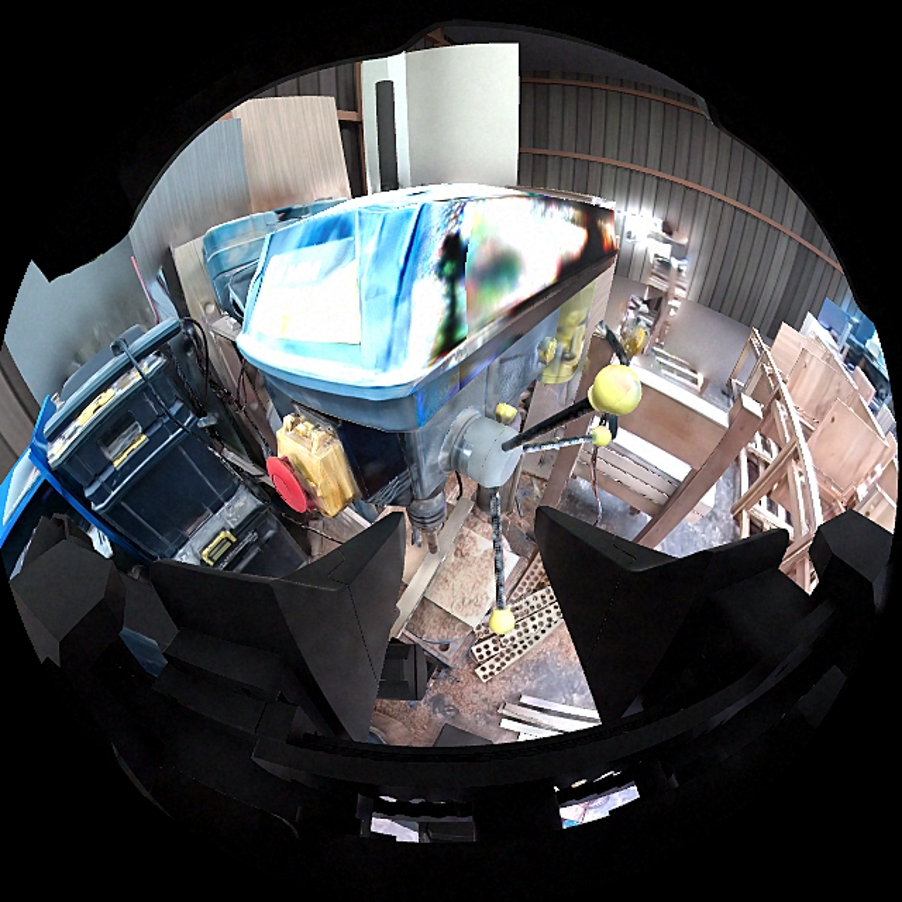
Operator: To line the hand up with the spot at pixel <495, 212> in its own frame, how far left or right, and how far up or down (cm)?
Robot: Right by 1.6 cm, then up by 13.3 cm
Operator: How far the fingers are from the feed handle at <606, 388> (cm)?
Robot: About 9.0 cm
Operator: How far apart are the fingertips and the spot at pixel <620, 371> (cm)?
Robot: About 10.0 cm
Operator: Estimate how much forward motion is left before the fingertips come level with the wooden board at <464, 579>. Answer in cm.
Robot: About 31.6 cm
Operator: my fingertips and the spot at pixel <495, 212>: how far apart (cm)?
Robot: About 14.6 cm
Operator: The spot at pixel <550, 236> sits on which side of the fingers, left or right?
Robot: Right
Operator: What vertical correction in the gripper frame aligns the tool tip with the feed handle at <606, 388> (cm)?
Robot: Up by 4.5 cm
